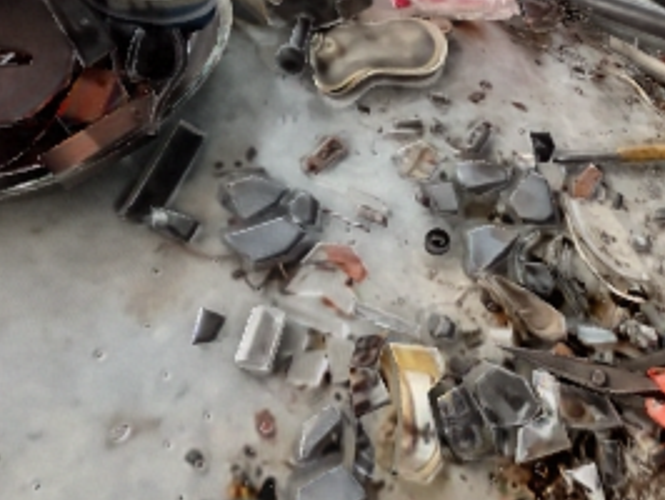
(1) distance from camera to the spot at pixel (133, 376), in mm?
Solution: 245 mm
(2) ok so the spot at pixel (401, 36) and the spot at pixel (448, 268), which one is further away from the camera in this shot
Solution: the spot at pixel (401, 36)
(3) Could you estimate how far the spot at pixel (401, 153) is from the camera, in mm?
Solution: 281 mm
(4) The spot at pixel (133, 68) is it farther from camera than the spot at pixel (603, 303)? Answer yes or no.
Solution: yes
